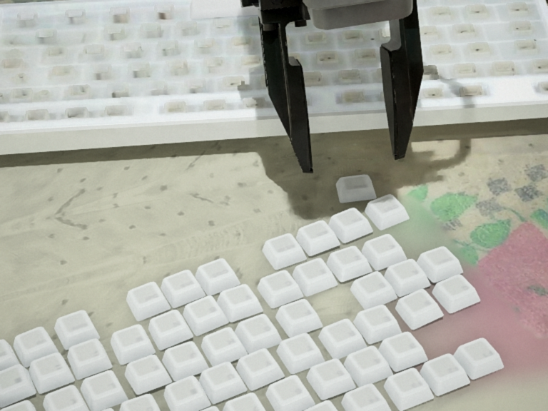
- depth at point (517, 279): 625 mm
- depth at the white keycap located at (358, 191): 665 mm
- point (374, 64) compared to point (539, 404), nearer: Point (539, 404)
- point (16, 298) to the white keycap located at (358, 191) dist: 167 mm
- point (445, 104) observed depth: 682 mm
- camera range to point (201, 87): 704 mm
